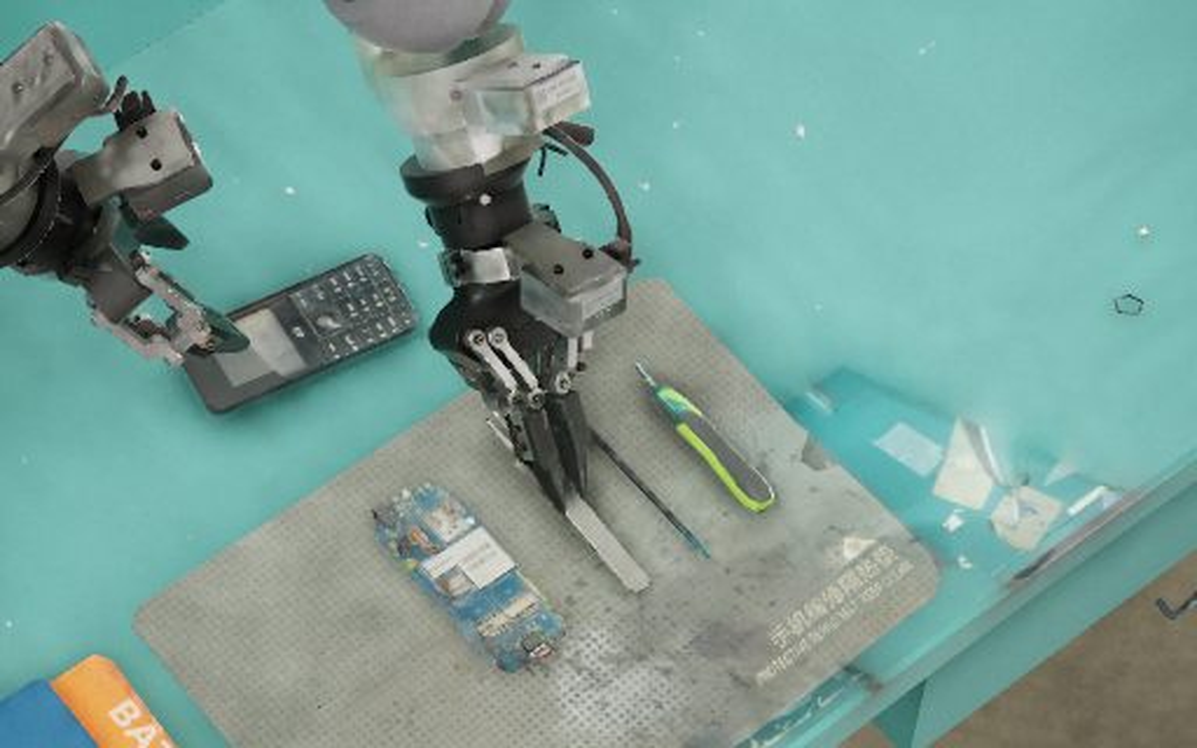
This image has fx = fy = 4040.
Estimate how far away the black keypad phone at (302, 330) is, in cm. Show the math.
Physical size ~ 12.7 cm
Opposite edges: (187, 380), (401, 288)
Size in pixels = sqrt((401 - 187)**2 + (380 - 288)**2) = 233 px
Distance from the camera = focal length * physical size / size in pixels = 4040 * 12.7 / 233 = 220.2 cm
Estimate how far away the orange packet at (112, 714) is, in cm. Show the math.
Physical size ~ 3.2 cm
Opposite edges: (89, 732), (137, 696)
Size in pixels = sqrt((137 - 89)**2 + (732 - 696)**2) = 60 px
Distance from the camera = focal length * physical size / size in pixels = 4040 * 3.2 / 60 = 215.5 cm
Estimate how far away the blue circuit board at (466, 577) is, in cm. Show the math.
Physical size ~ 4.8 cm
Opposite edges: (435, 605), (502, 546)
Size in pixels = sqrt((502 - 435)**2 + (605 - 546)**2) = 89 px
Distance from the camera = focal length * physical size / size in pixels = 4040 * 4.8 / 89 = 217.9 cm
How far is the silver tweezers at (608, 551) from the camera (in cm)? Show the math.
Physical size ~ 6.3 cm
Opposite edges: (565, 500), (642, 591)
Size in pixels = sqrt((642 - 565)**2 + (591 - 500)**2) = 119 px
Distance from the camera = focal length * physical size / size in pixels = 4040 * 6.3 / 119 = 213.9 cm
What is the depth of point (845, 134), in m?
2.266
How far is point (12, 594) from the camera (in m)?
2.081
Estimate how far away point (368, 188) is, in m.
2.232
